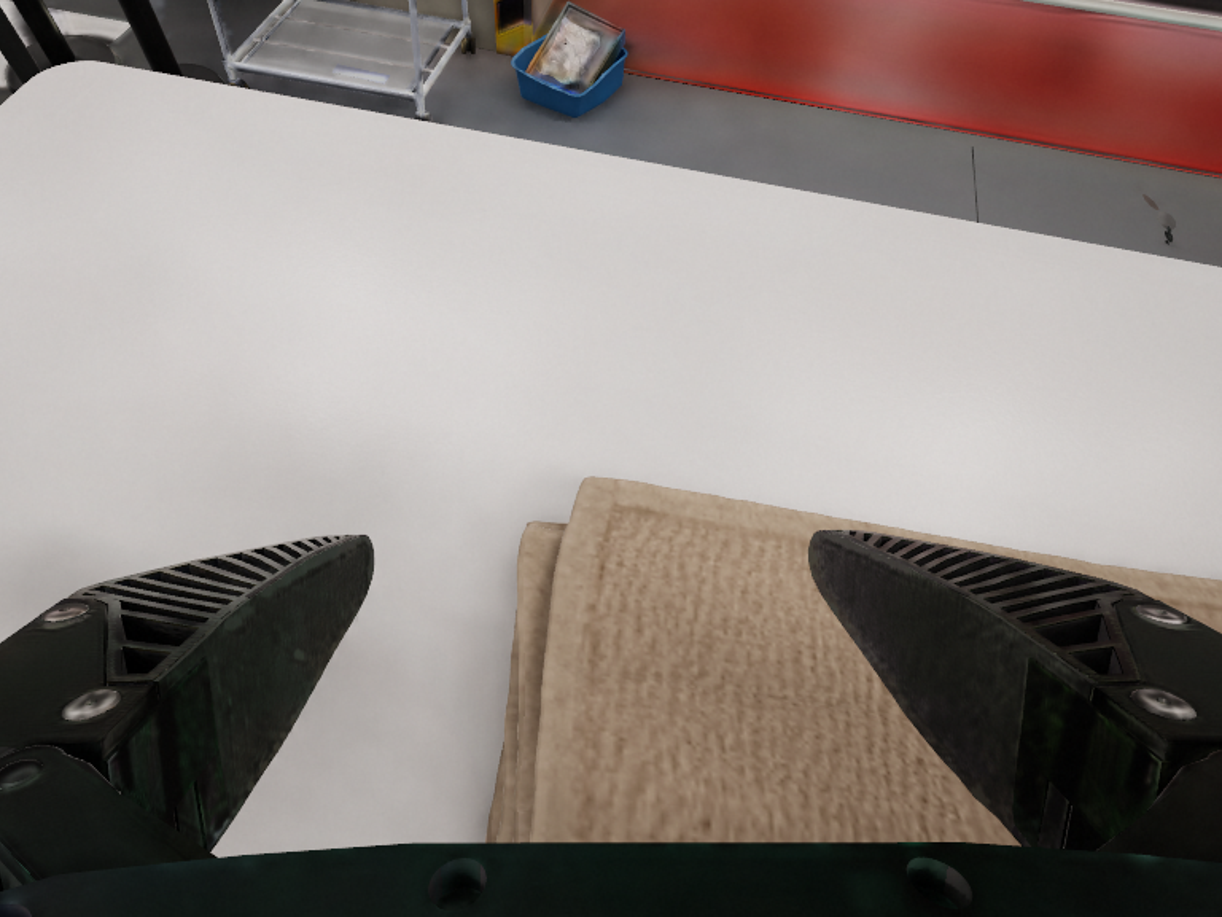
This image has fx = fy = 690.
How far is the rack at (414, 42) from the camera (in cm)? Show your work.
Real span ≈ 58.1 cm
Edge pixels: (223, 61), (448, 61)
Apparent span = 448 - 223 = 225 px
Depth = focal length * real span / apparent span = 690 * 58.1 / 225 = 178.2 cm
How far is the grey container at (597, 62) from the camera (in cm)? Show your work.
Real span ≈ 19.6 cm
Edge pixels: (547, 33), (606, 70)
Apparent span = sqrt((606 - 547)^2 + (70 - 33)^2) = 70 px
Depth = focal length * real span / apparent span = 690 * 19.6 / 70 = 193.2 cm
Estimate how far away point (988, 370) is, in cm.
40.4
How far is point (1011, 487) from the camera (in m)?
0.363
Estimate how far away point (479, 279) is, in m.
0.430
